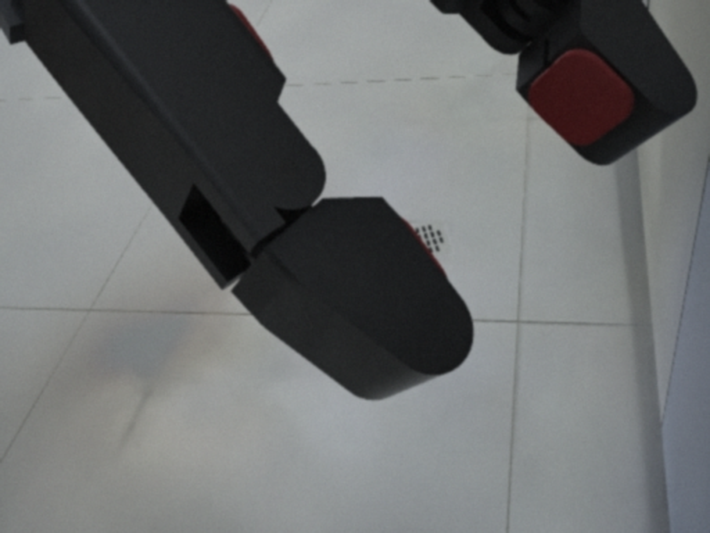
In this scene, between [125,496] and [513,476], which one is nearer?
[513,476]

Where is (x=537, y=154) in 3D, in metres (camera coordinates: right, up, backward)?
(0.378, 0.231, -1.587)

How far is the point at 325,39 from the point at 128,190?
74.3cm

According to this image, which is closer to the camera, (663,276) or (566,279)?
(663,276)

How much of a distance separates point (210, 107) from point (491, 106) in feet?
5.360

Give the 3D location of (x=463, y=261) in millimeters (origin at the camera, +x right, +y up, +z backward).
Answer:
(198, 9, -1390)

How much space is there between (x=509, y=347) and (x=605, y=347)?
0.147 meters

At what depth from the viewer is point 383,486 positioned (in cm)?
108.2

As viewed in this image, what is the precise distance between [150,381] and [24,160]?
908 mm

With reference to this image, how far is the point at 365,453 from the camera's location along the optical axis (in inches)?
44.39

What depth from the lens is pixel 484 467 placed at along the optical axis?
1.078 meters

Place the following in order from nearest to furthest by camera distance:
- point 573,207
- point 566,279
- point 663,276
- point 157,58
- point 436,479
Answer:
point 157,58, point 663,276, point 436,479, point 566,279, point 573,207

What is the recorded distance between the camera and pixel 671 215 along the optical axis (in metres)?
0.945

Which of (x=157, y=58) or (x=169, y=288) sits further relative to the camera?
(x=169, y=288)

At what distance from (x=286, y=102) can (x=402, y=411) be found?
3.307ft

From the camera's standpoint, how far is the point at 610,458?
1.056 metres

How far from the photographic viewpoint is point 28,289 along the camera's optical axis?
5.052 feet

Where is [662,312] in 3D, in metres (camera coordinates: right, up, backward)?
(0.407, -0.062, -1.014)

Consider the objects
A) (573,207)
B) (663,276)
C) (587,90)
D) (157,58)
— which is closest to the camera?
(157,58)

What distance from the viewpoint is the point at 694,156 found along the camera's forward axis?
0.793 meters

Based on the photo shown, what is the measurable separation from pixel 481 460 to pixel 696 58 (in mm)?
597

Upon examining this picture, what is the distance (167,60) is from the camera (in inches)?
7.32

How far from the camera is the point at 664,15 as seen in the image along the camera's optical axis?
1062 mm
